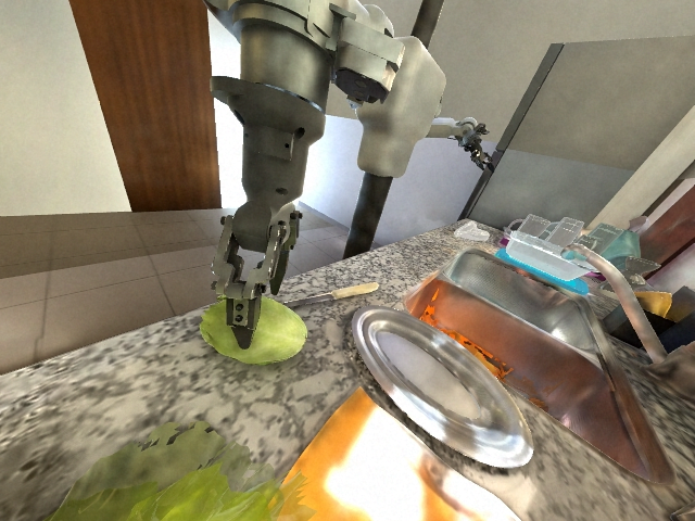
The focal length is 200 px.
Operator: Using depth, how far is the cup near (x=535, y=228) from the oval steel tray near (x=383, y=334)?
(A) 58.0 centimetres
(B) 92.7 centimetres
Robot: B
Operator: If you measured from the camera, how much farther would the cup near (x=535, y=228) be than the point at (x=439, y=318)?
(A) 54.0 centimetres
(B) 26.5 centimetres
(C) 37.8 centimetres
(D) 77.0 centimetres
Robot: B
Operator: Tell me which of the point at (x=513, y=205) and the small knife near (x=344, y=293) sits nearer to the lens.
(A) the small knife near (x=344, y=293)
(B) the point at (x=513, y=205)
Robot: A
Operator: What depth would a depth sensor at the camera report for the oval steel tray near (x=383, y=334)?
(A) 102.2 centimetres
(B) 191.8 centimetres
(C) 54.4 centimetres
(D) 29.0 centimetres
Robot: D
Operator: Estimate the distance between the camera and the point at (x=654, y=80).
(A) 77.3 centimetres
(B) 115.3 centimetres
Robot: A
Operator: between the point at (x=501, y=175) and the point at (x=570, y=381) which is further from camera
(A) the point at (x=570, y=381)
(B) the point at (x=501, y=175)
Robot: B
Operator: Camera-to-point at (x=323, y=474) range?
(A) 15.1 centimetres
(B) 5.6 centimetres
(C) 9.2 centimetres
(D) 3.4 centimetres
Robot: A
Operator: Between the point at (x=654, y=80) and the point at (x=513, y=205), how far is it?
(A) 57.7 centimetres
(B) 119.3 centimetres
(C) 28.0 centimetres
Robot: A
